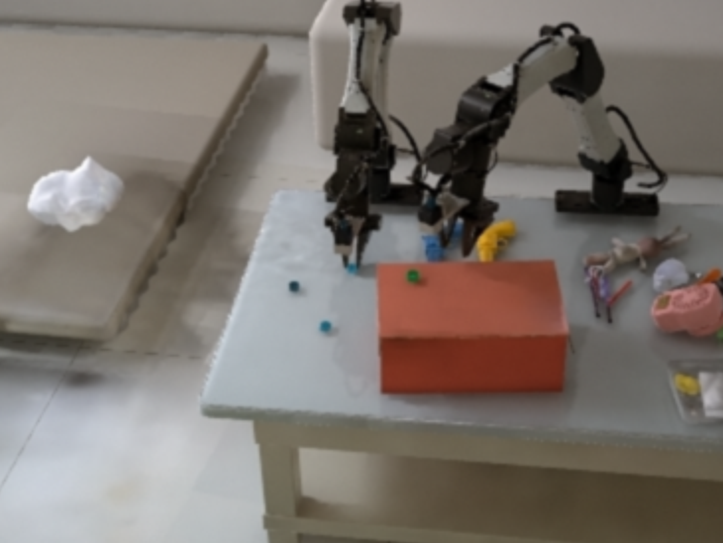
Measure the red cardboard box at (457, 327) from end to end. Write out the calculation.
Physical size: about 30.2 cm
Opposite edges: (378, 329), (568, 325)
Size in pixels = sqrt((568 - 378)^2 + (329 - 325)^2) = 190 px
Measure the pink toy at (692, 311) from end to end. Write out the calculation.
Physical size: about 11.5 cm
Opposite edges: (654, 320), (722, 305)
Size in pixels = sqrt((722 - 654)^2 + (320 - 305)^2) = 70 px
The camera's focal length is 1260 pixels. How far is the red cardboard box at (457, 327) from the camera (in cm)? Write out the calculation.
Distance = focal length * physical size / size in pixels = 1260 * 30.2 / 190 = 200.3 cm
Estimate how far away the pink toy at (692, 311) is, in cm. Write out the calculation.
Distance = focal length * physical size / size in pixels = 1260 * 11.5 / 70 = 207.0 cm
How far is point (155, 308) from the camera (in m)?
3.028
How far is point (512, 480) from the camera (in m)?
2.350
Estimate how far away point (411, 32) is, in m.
3.352
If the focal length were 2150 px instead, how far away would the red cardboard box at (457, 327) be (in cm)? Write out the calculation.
Distance = focal length * physical size / size in pixels = 2150 * 30.2 / 190 = 341.7 cm
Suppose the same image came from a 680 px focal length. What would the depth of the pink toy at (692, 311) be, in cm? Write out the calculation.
Distance = focal length * physical size / size in pixels = 680 * 11.5 / 70 = 111.7 cm
